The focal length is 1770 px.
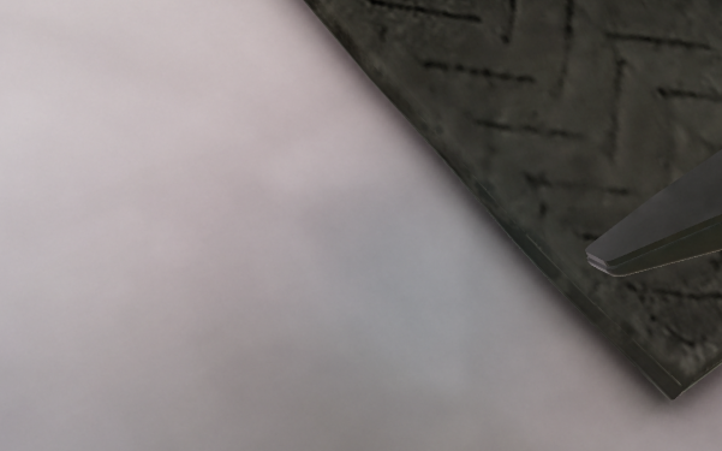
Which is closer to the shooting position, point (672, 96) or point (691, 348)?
point (691, 348)

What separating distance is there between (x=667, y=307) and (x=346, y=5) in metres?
0.113

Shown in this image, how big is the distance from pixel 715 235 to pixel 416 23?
0.226 m

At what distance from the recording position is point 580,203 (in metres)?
0.450

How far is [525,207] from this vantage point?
0.446m

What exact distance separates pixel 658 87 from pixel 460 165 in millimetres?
61

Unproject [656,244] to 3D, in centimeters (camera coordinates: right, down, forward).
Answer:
(4.2, 0.3, 25.1)

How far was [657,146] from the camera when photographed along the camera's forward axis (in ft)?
1.516

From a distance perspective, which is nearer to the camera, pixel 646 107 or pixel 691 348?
pixel 691 348

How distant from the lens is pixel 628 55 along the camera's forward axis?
0.472 m

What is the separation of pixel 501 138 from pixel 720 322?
0.237 feet

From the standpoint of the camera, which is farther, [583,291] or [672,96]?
[672,96]

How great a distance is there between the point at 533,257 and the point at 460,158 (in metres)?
0.031

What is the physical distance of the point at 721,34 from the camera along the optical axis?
0.482 metres

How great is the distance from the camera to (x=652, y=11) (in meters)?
0.479

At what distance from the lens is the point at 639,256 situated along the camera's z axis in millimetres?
253

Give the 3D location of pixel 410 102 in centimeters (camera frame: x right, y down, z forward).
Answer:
(1.3, -3.1, 45.4)

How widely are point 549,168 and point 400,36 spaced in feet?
0.169

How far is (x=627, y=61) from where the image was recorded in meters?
0.471

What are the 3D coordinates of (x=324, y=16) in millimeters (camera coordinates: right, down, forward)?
(-9, -54, 462)

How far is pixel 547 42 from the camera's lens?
468mm
